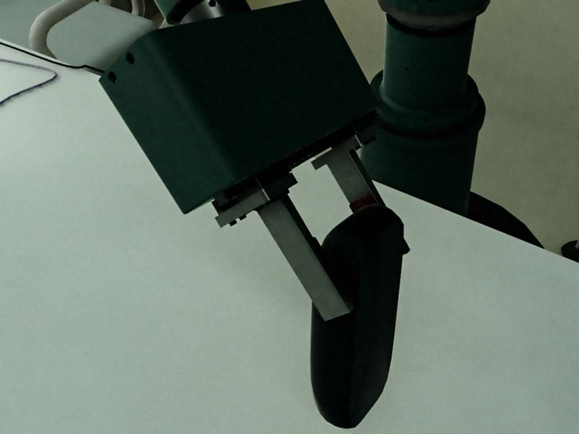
The point at x=478, y=335 and the point at x=189, y=194: which is further from the camera? Use a full sentence.
Between the point at x=478, y=335 and the point at x=189, y=194, the greater distance from the camera belongs to the point at x=478, y=335.
From where the camera stands, is the point at x=405, y=216 or the black case at x=374, y=283 closer? Use a full sentence.
Weighing the point at x=405, y=216 against the black case at x=374, y=283 for camera distance, the nearer is the black case at x=374, y=283.
How far off is the point at x=148, y=215 from the black case at x=374, y=283 (centimeters)? Roughly is fine. Use a full sentence.
The segment joining the black case at x=374, y=283 and the point at x=148, y=215 has a length of 33cm.
Need depth of the point at x=419, y=66 from the camera. (in centimeters) Roughly is fine. Use a full sentence.
The depth of the point at x=419, y=66 is 71cm.
